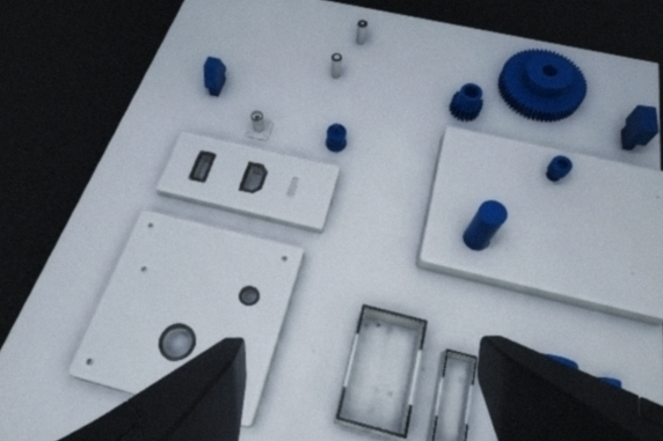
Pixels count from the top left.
[request] Relative to the claw's center line in the wrist camera, how far up or down is the blue block at pixel (211, 73)? Measure in centimeters. Roughly is fine.
[reply] 7 cm up
[request] does the blue plug block at pixel (632, 136) fall within 50 cm of gripper tips
[reply] Yep
[request] what in-plane offset gets the end effector aligned with the small blue cylinder at pixel (556, 168) in the wrist cam view
Measure in centimeters. Roughly is fine.
[reply] 15 cm right; 1 cm up
[request] What's the forward offset of the blue peg at pixel (479, 232) from the fingertips along the tool axis? Measure in centimeters. Roughly is fine.
[reply] 19 cm
[request] Please find the distance between the surface at (277, 345) and the gripper's fingertips. Measure in centimeters. Roughly is fine.
[reply] 20 cm
